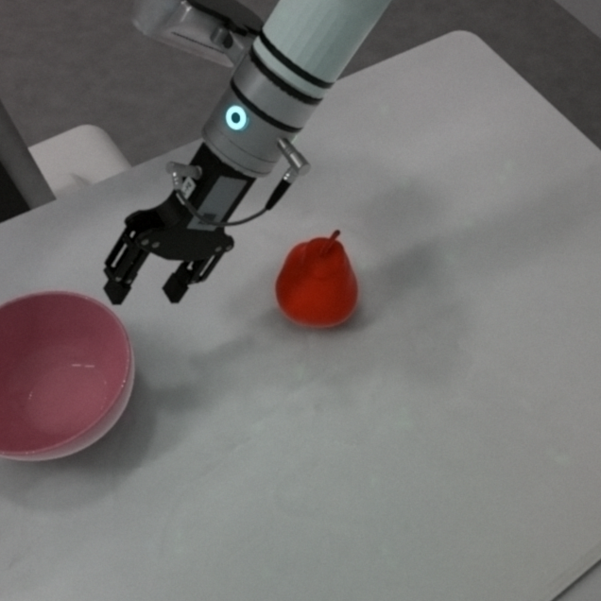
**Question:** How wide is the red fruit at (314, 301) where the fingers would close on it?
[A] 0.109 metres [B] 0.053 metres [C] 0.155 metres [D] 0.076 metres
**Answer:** [D] 0.076 metres

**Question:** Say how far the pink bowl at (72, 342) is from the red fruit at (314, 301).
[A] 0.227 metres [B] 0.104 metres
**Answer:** [A] 0.227 metres

